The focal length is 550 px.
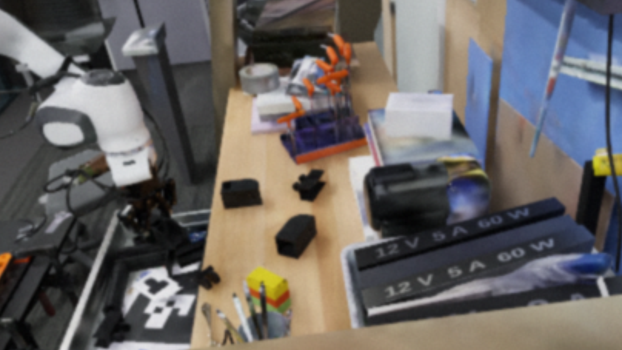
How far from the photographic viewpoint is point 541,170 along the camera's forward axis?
120.3cm

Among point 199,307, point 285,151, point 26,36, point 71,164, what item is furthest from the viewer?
point 71,164

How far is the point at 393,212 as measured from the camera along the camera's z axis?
81.0cm

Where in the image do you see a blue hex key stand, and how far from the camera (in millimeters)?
(314,133), 1325 millimeters

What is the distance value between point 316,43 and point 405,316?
1100mm

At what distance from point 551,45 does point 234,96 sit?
928 mm

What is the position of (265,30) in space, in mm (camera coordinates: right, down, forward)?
(-128, -418, 1623)

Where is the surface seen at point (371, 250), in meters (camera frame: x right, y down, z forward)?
(0.090, 0.112, 0.806)

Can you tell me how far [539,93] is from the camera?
125.0cm

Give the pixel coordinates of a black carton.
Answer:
[485,225]

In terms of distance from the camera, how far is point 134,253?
1.458 m

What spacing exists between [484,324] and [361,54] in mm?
1537

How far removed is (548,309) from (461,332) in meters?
0.083

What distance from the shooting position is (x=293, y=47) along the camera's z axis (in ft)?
5.364

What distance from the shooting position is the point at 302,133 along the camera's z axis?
1.323 meters

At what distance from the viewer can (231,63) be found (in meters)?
1.717

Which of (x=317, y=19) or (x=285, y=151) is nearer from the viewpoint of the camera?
(x=285, y=151)

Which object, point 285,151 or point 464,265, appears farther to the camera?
point 285,151

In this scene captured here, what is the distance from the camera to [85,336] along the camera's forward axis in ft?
4.014
